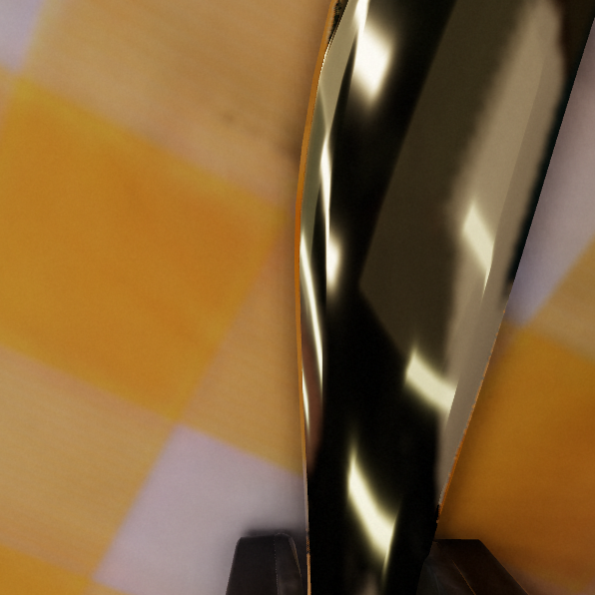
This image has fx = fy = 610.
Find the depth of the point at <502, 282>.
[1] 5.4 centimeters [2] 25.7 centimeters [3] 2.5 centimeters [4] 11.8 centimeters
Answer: 1
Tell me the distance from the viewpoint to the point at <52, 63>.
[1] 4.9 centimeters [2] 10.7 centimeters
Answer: 1
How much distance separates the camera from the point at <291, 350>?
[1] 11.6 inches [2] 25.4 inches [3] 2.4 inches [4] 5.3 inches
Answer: 3
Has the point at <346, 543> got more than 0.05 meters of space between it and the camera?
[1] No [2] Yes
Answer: 2
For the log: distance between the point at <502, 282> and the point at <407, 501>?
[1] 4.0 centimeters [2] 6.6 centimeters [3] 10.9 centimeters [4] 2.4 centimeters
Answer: 4
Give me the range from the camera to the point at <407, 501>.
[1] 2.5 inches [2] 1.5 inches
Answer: 1
